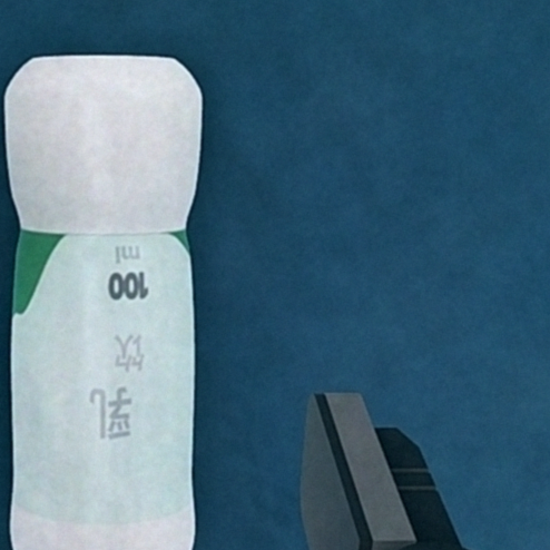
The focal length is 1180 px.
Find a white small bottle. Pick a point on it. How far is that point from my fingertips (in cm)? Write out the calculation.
Where the fingertips would meet: pixel (88, 449), depth ~ 17.5 cm
White small bottle: pixel (118, 143), depth ~ 20.4 cm
Ahead = object depth - fingertip depth = 20.4 - 17.5 = 2.9 cm
Right of the fingertips ~ 0.5 cm
Down from the fingertips ~ -5.0 cm
Total distance = sqrt(ahead**2 + right**2 + down**2) = sqrt(2.9**2 + 0.5**2 + (-5.0)**2) = 5.8 cm
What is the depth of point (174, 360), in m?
0.218
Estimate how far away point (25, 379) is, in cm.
22.0
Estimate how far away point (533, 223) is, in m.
0.244
